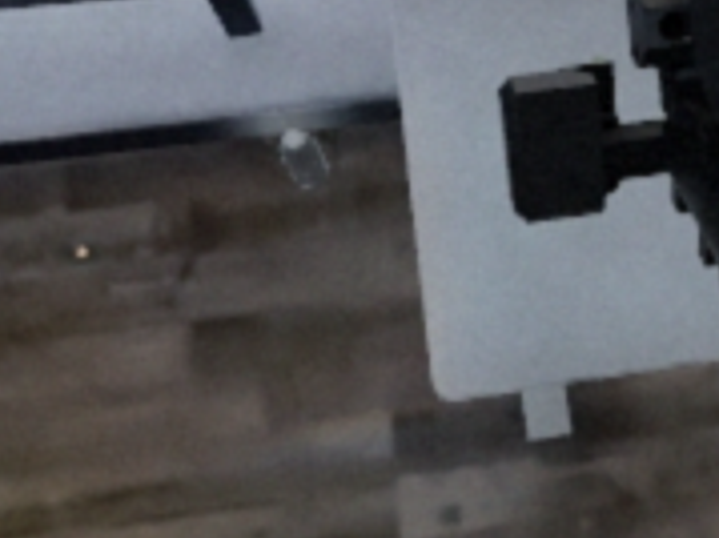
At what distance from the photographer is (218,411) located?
1.602 meters

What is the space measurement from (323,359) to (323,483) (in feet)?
0.645

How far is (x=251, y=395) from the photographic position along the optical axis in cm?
160.1

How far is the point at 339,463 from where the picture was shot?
61.11 inches

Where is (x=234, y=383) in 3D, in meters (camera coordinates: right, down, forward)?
(-0.185, 0.182, 1.609)

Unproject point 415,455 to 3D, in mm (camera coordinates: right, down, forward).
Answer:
(97, 297, 1537)

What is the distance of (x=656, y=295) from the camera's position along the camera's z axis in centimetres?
77.6

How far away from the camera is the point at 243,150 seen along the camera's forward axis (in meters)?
1.712

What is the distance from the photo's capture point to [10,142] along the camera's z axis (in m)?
1.684

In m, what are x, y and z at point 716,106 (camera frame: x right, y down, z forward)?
(0.131, -0.060, 0.328)

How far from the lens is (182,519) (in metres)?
1.567

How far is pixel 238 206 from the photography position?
1686mm

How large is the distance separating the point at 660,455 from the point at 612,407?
0.110 meters

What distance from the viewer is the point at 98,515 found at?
1588mm
